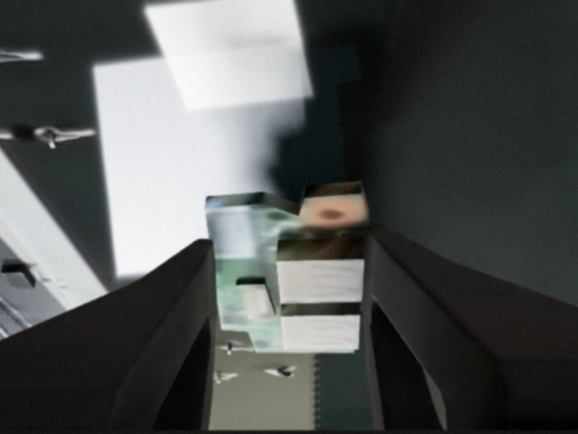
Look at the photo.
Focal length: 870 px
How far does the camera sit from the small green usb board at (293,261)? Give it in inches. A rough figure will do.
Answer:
I'd estimate 6 in.
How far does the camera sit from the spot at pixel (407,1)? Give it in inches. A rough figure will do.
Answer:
I'd estimate 5 in.
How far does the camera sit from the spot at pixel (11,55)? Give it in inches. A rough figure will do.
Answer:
I'd estimate 5 in.
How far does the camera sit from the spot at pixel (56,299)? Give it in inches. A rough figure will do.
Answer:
I'd estimate 8 in.
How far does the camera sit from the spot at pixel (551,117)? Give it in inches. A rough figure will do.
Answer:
I'd estimate 6 in.
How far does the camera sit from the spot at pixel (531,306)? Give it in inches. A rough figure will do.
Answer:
I'd estimate 4 in.
